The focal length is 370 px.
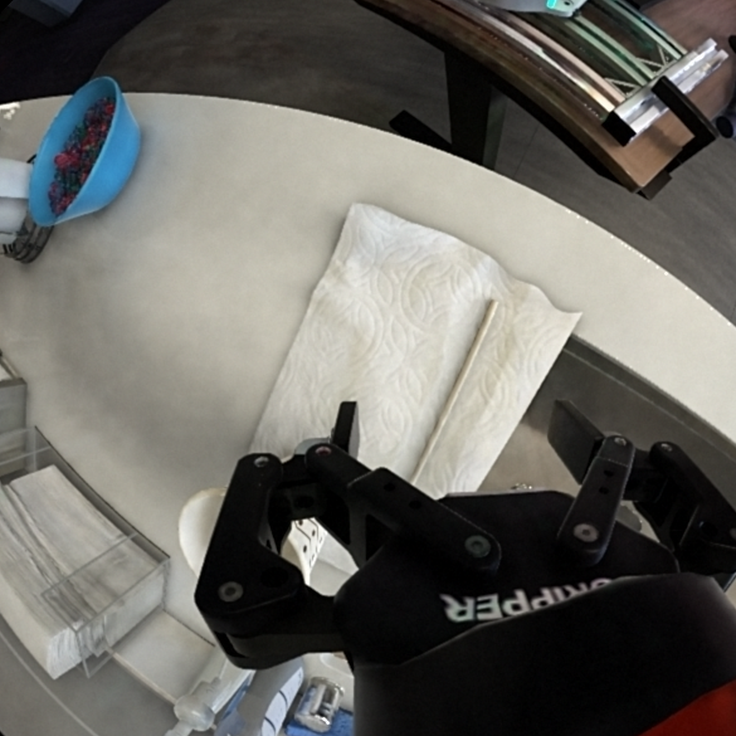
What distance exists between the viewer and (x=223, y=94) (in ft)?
3.954

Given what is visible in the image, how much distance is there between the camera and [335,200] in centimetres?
27.2

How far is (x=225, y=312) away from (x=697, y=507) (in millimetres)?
327

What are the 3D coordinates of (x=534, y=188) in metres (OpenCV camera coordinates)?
(0.508, -0.571, 0.997)

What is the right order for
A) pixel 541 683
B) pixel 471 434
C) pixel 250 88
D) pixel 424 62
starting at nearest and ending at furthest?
pixel 541 683, pixel 471 434, pixel 424 62, pixel 250 88

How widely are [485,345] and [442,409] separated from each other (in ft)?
0.183

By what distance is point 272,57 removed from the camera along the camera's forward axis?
1.144 metres

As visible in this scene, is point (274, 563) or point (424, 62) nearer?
point (274, 563)

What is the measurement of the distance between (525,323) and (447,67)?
51.9 centimetres

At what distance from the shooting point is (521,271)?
0.807 ft

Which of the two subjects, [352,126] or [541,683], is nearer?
[541,683]

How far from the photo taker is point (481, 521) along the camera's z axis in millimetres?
82

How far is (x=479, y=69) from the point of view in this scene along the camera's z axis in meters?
0.407

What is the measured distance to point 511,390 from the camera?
250 mm

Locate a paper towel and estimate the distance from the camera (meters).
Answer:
[401, 307], 0.263 meters

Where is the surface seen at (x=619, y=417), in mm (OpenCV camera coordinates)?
(310, 58, 386)

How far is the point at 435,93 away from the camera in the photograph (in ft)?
3.378

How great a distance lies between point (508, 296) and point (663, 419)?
32.6 cm

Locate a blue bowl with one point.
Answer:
(118,156)
